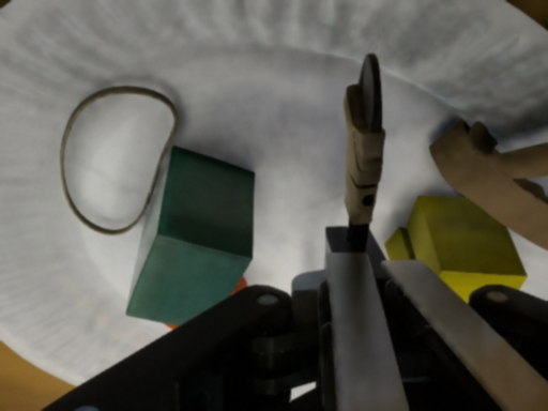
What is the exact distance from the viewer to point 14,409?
0.965ft

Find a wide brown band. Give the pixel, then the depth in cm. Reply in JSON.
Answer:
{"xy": [516, 162], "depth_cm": 14.4}

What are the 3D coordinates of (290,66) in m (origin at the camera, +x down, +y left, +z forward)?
(-0.038, -0.005, 0.149)

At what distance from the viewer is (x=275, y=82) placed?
152 millimetres

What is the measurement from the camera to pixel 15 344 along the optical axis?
8.49 inches

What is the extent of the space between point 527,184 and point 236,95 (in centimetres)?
9.3

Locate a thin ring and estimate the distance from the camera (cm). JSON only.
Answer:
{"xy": [74, 116], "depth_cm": 15.3}

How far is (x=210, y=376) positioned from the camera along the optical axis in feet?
0.338

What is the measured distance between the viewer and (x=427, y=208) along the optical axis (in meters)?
0.179

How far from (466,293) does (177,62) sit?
0.362ft

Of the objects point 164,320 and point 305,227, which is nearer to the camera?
point 164,320

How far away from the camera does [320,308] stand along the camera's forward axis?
4.63 inches

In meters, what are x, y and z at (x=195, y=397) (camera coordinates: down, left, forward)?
(0.038, 0.016, 0.108)

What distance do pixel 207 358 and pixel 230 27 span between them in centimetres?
7.7

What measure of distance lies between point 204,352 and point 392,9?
0.280 ft

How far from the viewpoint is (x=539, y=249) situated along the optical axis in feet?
0.620

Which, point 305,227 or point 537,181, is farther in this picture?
point 305,227

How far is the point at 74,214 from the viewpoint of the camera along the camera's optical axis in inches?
7.43

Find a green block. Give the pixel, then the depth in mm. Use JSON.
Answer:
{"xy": [192, 197], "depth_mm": 155}

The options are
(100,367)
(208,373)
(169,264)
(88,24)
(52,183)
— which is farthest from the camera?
(100,367)
